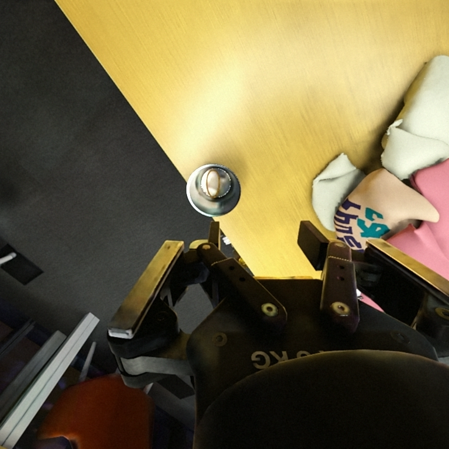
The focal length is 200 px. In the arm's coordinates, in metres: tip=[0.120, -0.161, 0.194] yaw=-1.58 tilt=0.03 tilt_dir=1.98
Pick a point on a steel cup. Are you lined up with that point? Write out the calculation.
Steel cup: pixel (204, 200)
Going straight down, the gripper lands at: (244, 178)
Error right in the image ≈ -0.067 m
Error up in the image ≈ -0.034 m
Image right, in the arm's axes = (cos(yaw), sin(yaw)) = (cos(-1.58), sin(-1.58)) = (-0.009, -1.000)
Image up, in the arm's axes = (-sin(yaw), cos(yaw)) = (1.000, -0.009)
Move = error right × image right + error up × image up = -0.067 × (-0.009, -1.000) + (-0.034) × (1.000, -0.009) = (-0.033, 0.067) m
Target = tip + move = (0.120, -0.161) + (-0.033, 0.067) = (0.087, -0.094) m
Distance to move = √((-0.033)² + 0.067²) = 0.075 m
Lined up (within 0.02 m)? 0.075 ≥ 0.02, so no
